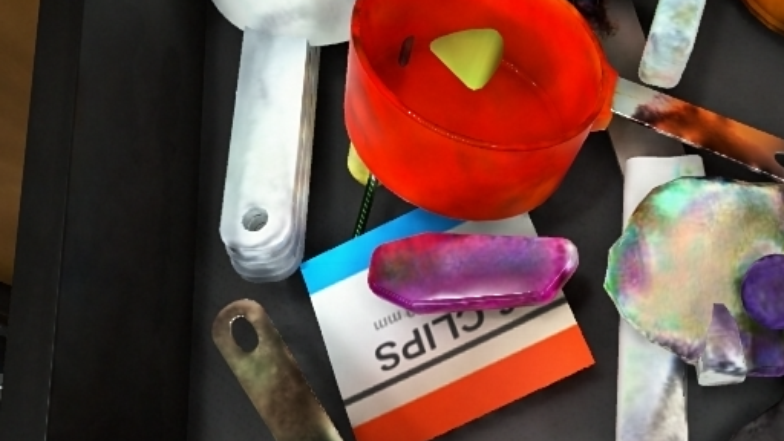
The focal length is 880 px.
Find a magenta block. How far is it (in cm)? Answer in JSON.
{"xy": [415, 288], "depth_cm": 24.4}
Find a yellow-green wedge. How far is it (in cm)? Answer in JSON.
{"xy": [487, 46], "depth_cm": 28.1}
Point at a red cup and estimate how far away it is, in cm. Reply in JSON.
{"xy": [545, 109], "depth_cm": 28.4}
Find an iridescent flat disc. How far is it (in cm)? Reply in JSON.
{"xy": [702, 248], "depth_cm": 24.3}
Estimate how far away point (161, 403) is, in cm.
26.3
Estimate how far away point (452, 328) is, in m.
0.258
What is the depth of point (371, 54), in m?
0.269
